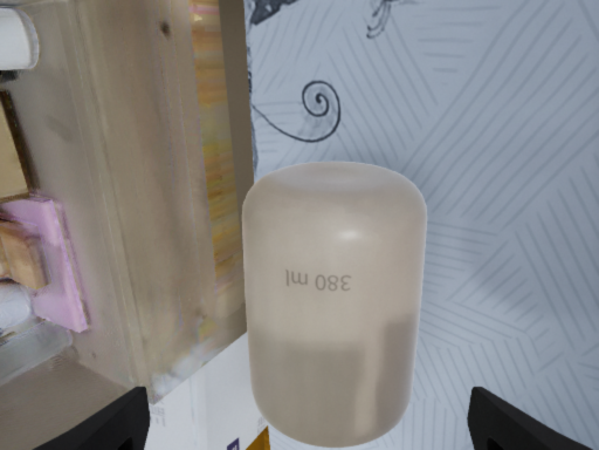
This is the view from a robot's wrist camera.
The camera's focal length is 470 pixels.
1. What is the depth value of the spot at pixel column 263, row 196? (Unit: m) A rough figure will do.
around 0.17m
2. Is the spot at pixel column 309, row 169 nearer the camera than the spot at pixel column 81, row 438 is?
no
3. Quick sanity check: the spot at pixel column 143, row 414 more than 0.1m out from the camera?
yes
